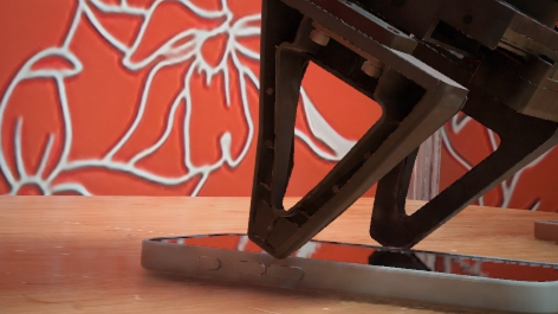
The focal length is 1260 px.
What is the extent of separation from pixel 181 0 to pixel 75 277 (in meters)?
0.664

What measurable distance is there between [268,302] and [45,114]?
60.5 centimetres

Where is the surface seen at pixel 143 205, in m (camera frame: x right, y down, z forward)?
(-0.092, 0.033, 0.857)

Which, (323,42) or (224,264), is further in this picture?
(224,264)

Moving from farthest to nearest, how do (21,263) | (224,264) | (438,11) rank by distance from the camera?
(21,263)
(224,264)
(438,11)

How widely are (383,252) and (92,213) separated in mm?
322

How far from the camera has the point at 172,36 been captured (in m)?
1.051

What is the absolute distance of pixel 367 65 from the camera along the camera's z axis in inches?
14.25

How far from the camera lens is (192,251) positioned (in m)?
0.429

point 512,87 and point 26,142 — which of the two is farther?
point 26,142

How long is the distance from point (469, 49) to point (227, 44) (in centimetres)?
68.4

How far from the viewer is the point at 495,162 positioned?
46.3cm

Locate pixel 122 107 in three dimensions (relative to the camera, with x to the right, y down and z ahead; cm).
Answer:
(-12.7, -4.0, 101.3)

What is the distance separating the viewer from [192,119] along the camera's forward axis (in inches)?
42.17

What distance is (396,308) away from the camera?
0.385 meters

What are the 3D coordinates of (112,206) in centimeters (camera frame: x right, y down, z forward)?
(-10.9, 3.3, 82.3)

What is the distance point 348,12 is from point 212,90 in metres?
0.728

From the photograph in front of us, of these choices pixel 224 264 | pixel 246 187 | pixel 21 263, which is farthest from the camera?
pixel 246 187

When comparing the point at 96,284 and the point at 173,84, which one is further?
the point at 173,84

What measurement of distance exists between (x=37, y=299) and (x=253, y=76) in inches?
30.58

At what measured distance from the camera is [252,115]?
3.696 ft

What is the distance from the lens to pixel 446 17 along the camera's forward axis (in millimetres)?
369

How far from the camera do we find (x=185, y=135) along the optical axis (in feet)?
3.495
